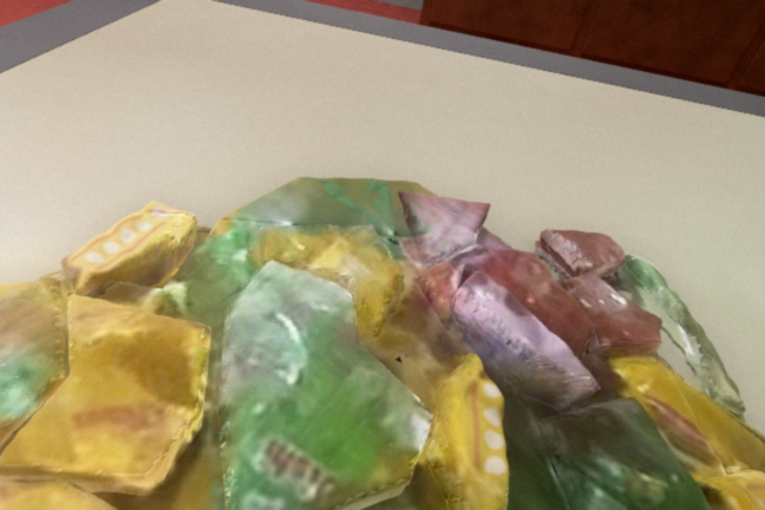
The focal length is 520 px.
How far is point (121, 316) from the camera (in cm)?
8.6
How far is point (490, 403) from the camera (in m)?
0.09
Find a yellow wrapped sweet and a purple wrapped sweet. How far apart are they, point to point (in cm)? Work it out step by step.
Yellow wrapped sweet: pixel (121, 427), depth: about 7.1 cm
Purple wrapped sweet: pixel (516, 332), depth: about 10.0 cm
Gap in the image plane: about 6.2 cm
Depth gap = 10.0 - 7.1 = 2.9 cm
Distance = sqrt(gap in the image plane^2 + depth gap^2) = sqrt(6.2^2 + 2.9^2) = 6.8 cm
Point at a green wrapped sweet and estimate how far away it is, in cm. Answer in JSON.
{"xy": [269, 206], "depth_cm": 13.1}
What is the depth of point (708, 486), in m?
0.09
